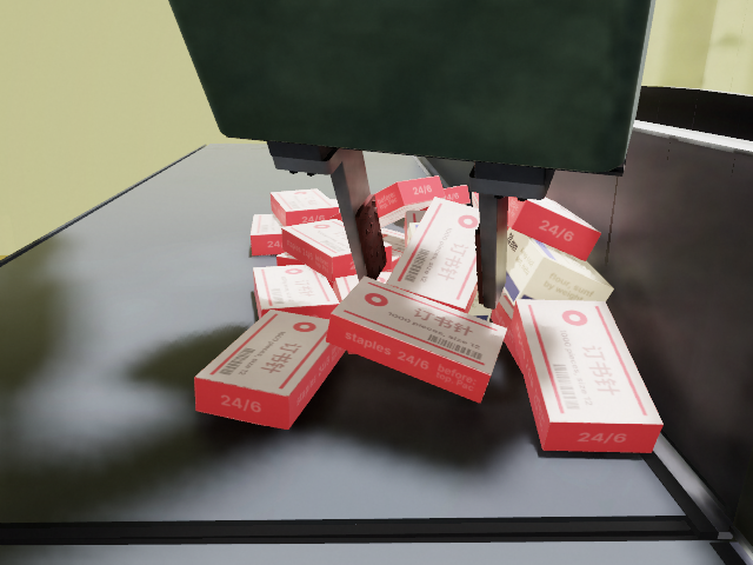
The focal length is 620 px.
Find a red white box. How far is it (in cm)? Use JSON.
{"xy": [367, 320], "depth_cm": 25.2}
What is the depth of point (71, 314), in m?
0.32
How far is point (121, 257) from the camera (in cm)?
41.9
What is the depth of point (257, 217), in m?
0.47
